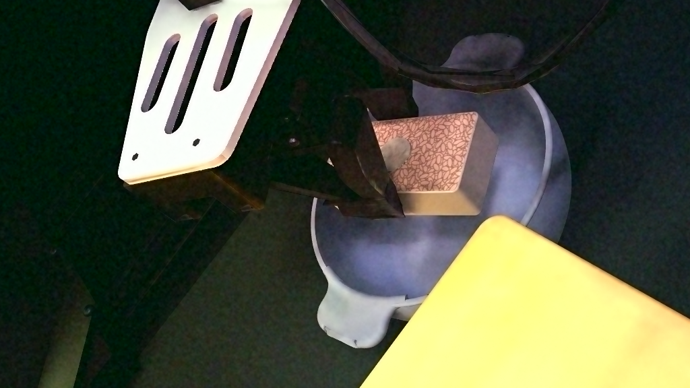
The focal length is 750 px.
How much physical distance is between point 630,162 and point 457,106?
8.6cm

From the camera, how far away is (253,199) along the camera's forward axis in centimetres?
20.9

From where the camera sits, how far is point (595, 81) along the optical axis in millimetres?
361

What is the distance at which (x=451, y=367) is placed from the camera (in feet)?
0.663

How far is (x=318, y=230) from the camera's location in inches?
13.80

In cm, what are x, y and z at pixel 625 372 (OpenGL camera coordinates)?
(6.5, -4.1, -17.3)

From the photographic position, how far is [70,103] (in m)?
0.616

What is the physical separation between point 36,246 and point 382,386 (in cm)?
44.0

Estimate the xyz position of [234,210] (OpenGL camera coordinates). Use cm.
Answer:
(-3.2, -0.5, -21.6)

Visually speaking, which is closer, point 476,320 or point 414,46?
point 476,320

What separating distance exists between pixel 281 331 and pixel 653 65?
23.0 centimetres

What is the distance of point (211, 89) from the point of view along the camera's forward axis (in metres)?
0.210

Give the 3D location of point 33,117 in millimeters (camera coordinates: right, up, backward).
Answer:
(-252, 62, -607)

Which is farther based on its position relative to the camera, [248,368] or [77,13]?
[77,13]

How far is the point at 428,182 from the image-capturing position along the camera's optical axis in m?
0.292

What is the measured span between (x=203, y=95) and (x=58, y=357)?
323mm

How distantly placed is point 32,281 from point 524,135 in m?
0.376

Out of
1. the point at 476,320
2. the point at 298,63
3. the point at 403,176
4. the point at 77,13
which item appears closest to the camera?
the point at 476,320

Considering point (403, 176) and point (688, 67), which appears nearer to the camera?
point (403, 176)

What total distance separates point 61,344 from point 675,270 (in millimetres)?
365

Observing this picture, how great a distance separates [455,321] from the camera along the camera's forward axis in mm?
208

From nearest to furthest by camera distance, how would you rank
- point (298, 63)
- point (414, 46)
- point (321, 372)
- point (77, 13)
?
point (321, 372), point (414, 46), point (298, 63), point (77, 13)

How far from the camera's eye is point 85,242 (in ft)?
1.945
